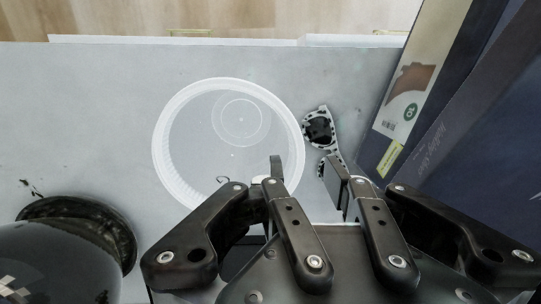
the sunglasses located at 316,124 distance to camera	30.3 cm
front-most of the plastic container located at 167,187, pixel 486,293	pixel 486,293
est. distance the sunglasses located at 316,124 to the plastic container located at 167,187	19.7 cm
